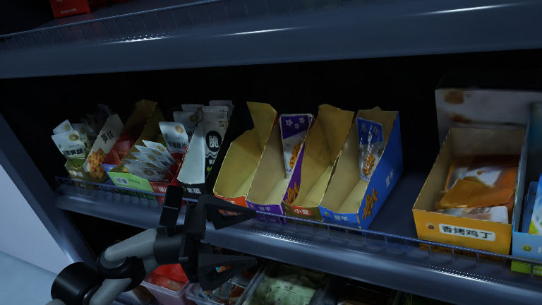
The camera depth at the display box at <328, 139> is 0.848 m.
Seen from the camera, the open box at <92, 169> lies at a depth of 1.057 m.
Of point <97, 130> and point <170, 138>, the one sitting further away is point <97, 130>.
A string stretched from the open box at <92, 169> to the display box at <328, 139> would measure 0.588 m.
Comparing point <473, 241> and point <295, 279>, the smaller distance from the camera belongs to point <473, 241>.
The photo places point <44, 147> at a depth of 1.145 m.
